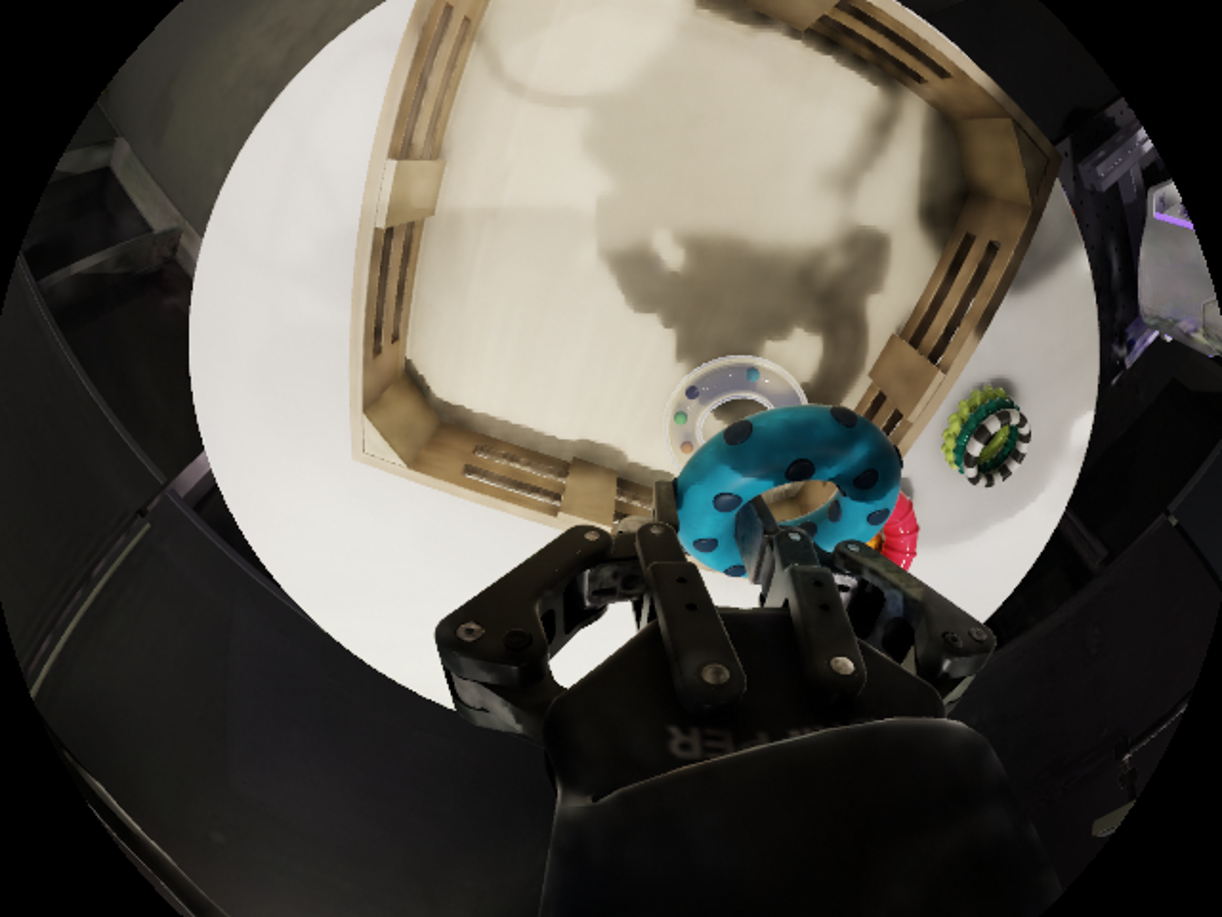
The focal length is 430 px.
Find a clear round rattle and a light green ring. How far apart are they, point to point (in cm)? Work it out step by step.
Clear round rattle: at (734, 369), depth ≈ 20.6 cm
Light green ring: at (980, 398), depth ≈ 20.4 cm
Difference in the image plane ≈ 17.6 cm
Depth difference = 20.6 - 20.4 = 0.2 cm
Distance = √(difference in the image plane² + depth difference²) = √(17.6² + 0.2²) = 17.6 cm
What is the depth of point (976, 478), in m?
0.213
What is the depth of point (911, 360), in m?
0.181
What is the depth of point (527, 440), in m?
0.264
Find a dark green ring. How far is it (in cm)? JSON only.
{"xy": [976, 415], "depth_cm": 20.3}
